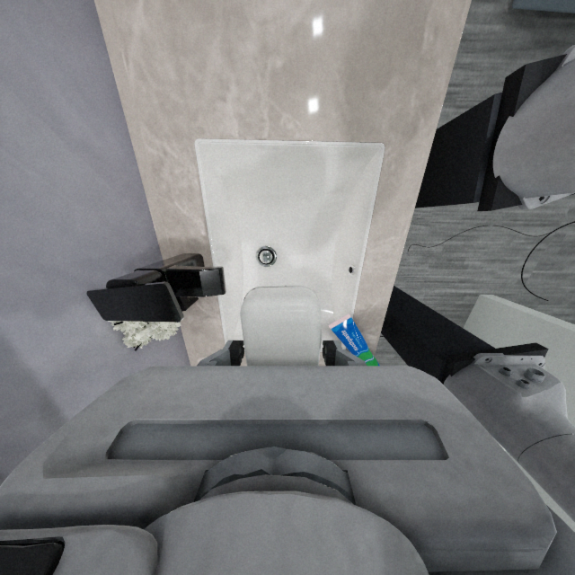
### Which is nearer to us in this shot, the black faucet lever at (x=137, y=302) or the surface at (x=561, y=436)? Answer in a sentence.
Comparing how far the black faucet lever at (x=137, y=302) and the surface at (x=561, y=436) are from the camera, the nearer is the black faucet lever at (x=137, y=302).

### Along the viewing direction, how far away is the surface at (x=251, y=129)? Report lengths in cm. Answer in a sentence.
Looking through the camera, the surface at (x=251, y=129) is about 27.0cm away.

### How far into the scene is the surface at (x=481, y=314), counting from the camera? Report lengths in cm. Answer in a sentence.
The image puts the surface at (x=481, y=314) at a depth of 124.6cm.

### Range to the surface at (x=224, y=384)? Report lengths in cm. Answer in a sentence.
Relative to the camera, the surface at (x=224, y=384) sits at a depth of 10.1cm.

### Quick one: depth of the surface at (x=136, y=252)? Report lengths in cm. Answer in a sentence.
The distance between the camera and the surface at (x=136, y=252) comes out to 28.8cm.

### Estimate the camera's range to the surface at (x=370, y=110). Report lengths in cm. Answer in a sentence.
Measured from the camera, the surface at (x=370, y=110) is 26.2cm away.

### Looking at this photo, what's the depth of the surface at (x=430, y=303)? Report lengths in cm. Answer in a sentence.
Seen from the camera, the surface at (x=430, y=303) lies at a depth of 128.5cm.

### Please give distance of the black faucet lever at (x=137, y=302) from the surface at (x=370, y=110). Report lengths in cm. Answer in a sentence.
The distance of the black faucet lever at (x=137, y=302) from the surface at (x=370, y=110) is about 43.1cm.

